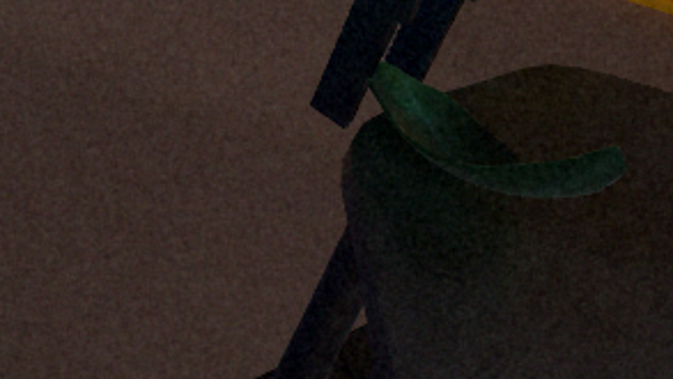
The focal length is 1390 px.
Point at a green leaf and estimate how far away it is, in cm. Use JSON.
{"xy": [460, 157], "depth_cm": 50.8}
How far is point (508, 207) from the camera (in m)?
0.498
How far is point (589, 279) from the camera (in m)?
0.475
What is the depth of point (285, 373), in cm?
57.2
